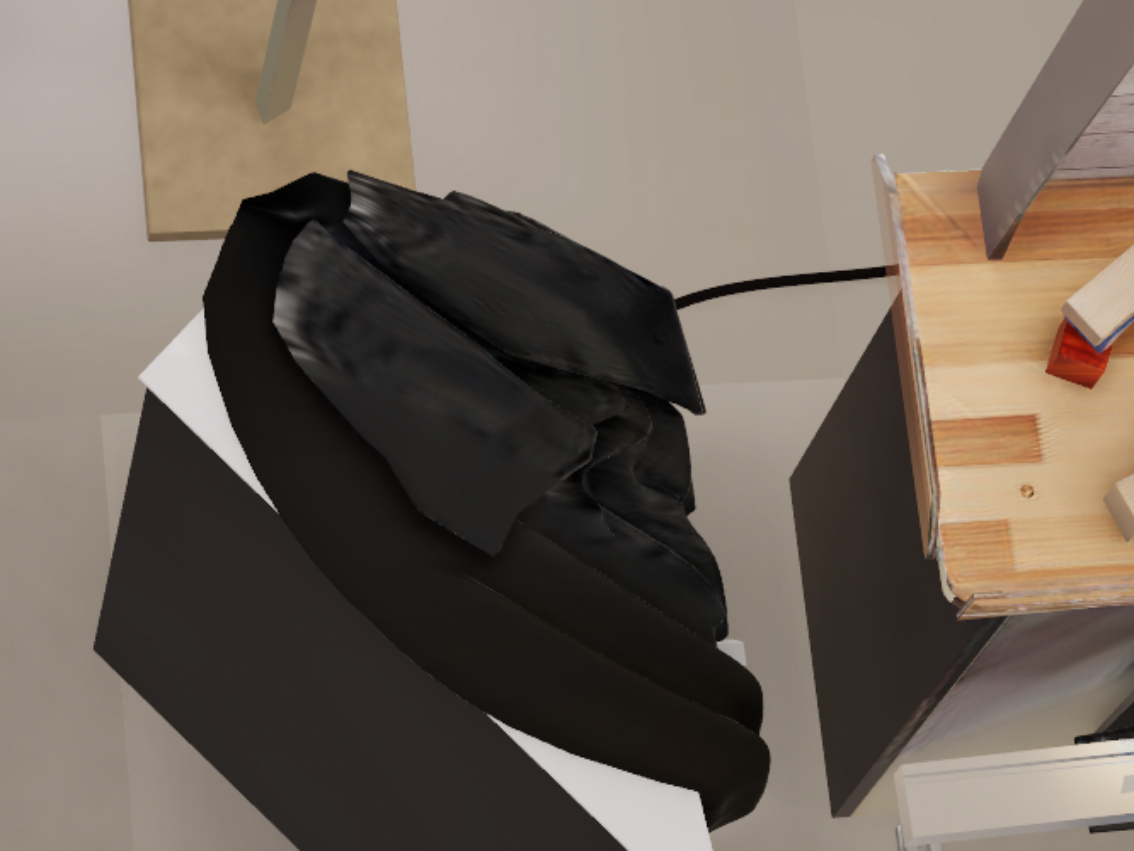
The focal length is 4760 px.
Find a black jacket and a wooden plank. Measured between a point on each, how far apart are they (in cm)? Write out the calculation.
Black jacket: pixel (387, 448), depth ≈ 256.0 cm
Wooden plank: pixel (1121, 295), depth ≈ 261.6 cm
Offset across the image ≈ 40.6 cm
Depth offset = 261.6 − 256.0 = 5.6 cm
Straight-line distance = √(offset across the image² + depth offset²) = √(40.6² + 5.6²) = 41.0 cm
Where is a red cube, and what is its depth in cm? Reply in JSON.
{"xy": [1068, 363], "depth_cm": 265.0}
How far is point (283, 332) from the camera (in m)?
2.589
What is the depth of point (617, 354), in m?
2.601
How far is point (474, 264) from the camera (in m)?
2.614
